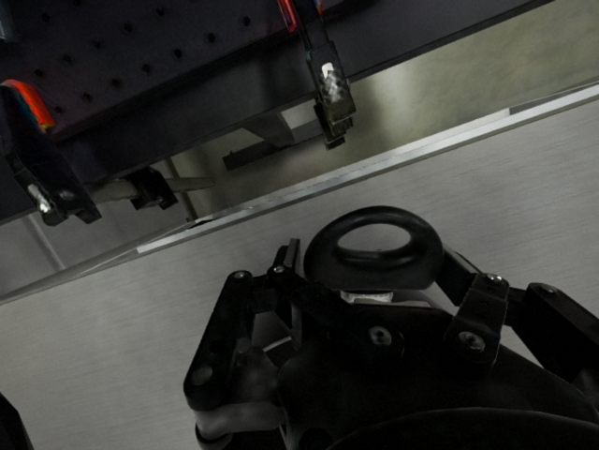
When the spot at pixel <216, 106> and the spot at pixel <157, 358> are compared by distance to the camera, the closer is the spot at pixel <216, 106>.
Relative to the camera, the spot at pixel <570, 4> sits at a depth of 90cm.
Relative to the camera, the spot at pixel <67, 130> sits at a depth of 17cm.
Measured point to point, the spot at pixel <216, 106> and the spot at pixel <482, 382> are 21cm apart.
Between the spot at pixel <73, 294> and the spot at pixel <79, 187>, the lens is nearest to the spot at pixel <79, 187>.
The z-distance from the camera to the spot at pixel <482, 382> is 6cm.
